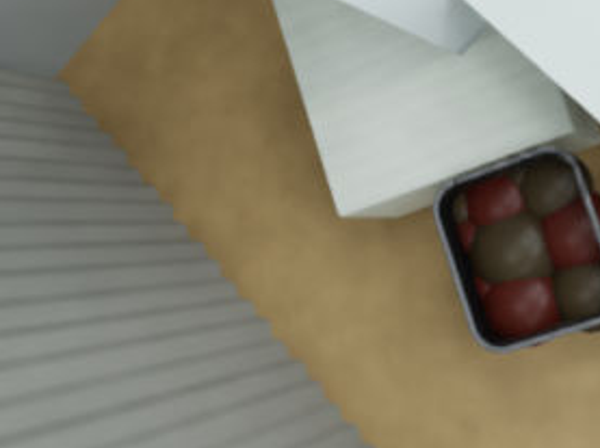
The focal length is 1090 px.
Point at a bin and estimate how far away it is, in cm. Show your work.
Position in the image: (549, 254)
Edge pixels: (507, 158), (566, 335)
Apparent span = sqrt((566 - 507)^2 + (335 - 158)^2) = 187 px
Actual span: about 40.0 cm
Depth = focal length * actual span / apparent span = 1090 * 40.0 / 187 = 233.2 cm
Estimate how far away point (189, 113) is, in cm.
315.5
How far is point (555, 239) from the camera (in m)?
2.39
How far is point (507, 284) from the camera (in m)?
2.42
